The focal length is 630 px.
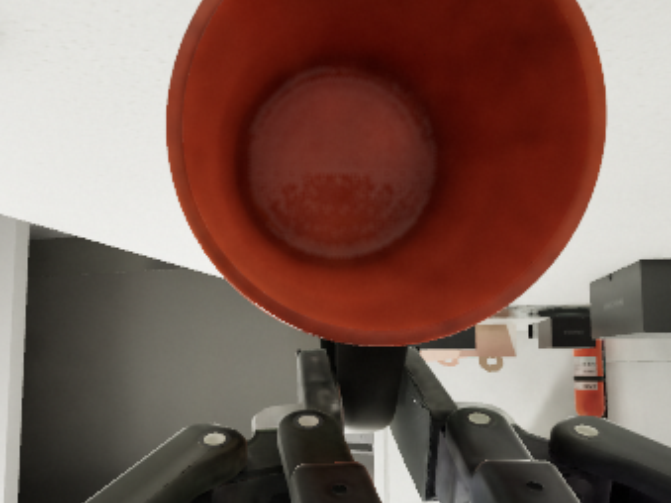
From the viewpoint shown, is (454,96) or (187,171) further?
(454,96)

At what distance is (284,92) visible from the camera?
20.0 cm

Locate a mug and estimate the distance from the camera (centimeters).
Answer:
(345, 141), 20.4 centimeters

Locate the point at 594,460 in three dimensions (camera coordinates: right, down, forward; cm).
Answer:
(4.5, 3.7, 11.5)

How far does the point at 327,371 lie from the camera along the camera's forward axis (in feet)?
0.490

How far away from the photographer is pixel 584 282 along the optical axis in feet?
2.900

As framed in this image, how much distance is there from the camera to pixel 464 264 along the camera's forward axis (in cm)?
16.0

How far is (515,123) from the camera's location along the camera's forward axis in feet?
0.535

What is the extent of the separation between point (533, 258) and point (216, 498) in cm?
8.0

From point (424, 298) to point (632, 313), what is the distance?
2.078ft

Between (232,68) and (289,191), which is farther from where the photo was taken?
(289,191)

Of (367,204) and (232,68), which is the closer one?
(232,68)

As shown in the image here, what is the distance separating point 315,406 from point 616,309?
2.338 ft

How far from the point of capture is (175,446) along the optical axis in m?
0.109

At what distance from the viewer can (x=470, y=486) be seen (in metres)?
0.107

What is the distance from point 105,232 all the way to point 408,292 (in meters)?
0.413

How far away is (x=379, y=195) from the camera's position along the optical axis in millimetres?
206

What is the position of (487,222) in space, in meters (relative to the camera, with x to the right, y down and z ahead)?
(0.038, -0.007, 0.167)
